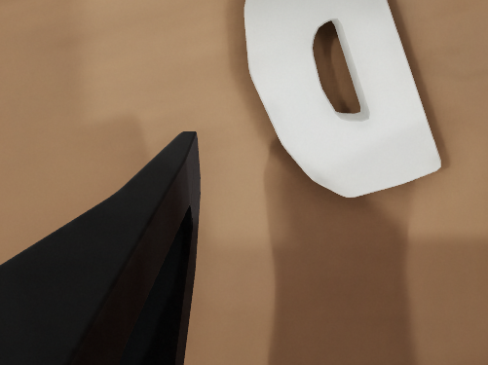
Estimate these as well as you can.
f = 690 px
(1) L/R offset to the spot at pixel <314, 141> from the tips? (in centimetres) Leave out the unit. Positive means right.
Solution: -0.7
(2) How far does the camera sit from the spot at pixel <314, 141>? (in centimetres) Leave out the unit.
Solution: 16.0
